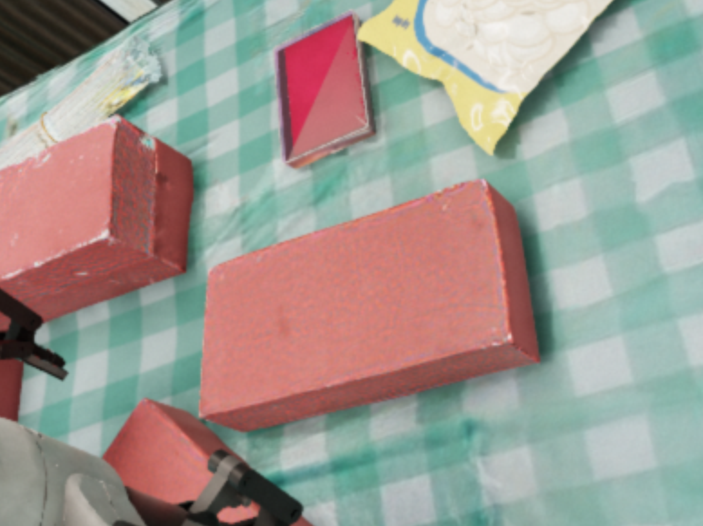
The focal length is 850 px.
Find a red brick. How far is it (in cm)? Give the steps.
Pixel: (423, 322)
Endpoints: (335, 226), (379, 402)
Size in the image = sqrt((379 - 335)^2 + (402 - 226)^2) = 181 px
True size ≈ 12.4 cm
Distance from the camera = focal length * true size / size in the image = 850 * 12.4 / 181 = 58.2 cm
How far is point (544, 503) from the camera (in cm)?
50.2
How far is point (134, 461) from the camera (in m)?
0.598
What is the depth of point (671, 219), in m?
0.541
